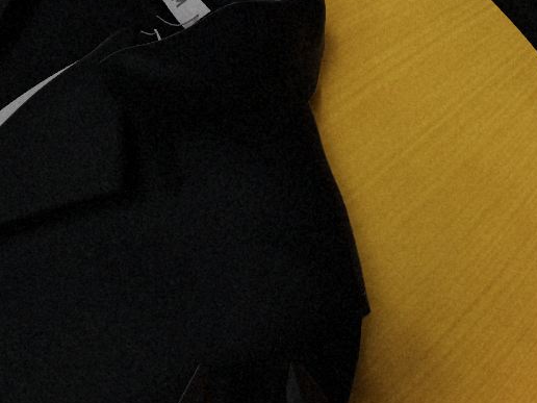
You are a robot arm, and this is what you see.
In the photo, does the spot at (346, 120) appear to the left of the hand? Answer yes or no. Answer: No
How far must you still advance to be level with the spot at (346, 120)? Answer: The spot at (346, 120) is 10.4 cm ahead.
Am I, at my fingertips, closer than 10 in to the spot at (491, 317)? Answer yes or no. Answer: Yes
